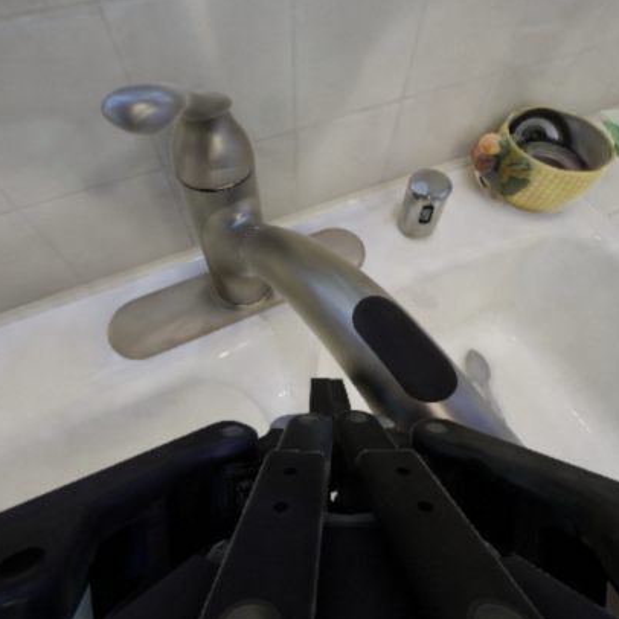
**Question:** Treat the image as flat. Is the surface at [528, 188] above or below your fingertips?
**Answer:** Above.

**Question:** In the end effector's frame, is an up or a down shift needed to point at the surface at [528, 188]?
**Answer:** Up.

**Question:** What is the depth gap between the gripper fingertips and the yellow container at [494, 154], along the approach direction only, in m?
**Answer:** Around 0.277 m.

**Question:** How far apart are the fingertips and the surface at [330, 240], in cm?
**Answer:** Around 26.7 cm.

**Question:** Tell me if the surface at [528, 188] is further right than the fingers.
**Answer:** Yes.

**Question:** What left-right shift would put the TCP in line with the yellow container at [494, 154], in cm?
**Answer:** 19.9 cm right.

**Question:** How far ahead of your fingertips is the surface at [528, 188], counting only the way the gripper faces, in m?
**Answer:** Around 0.268 m.

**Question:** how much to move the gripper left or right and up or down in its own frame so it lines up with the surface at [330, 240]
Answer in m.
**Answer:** 0.017 m right, then 0.076 m up.

